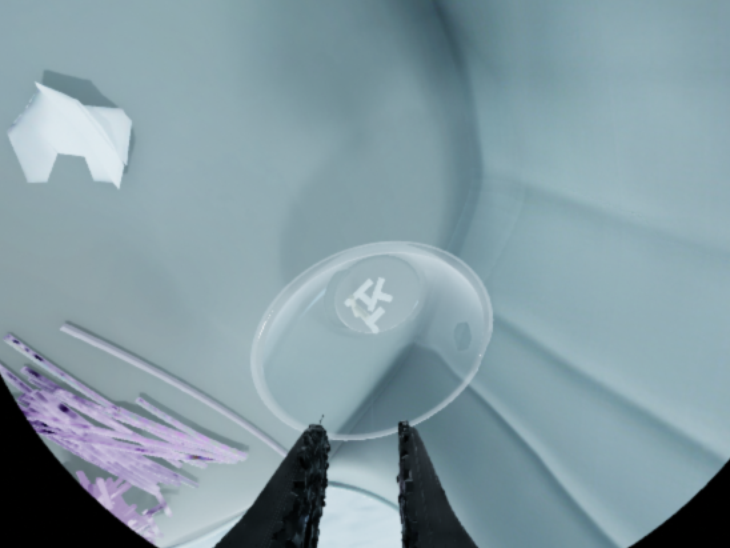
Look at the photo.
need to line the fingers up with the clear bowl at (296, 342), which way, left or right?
Left.

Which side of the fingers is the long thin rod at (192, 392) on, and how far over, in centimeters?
Left by 9.9cm.

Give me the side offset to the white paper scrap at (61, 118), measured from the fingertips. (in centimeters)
Left by 10.2cm.

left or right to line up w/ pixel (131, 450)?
Left.

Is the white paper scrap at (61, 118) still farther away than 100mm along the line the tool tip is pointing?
No.

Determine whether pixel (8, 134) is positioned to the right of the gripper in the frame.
No.

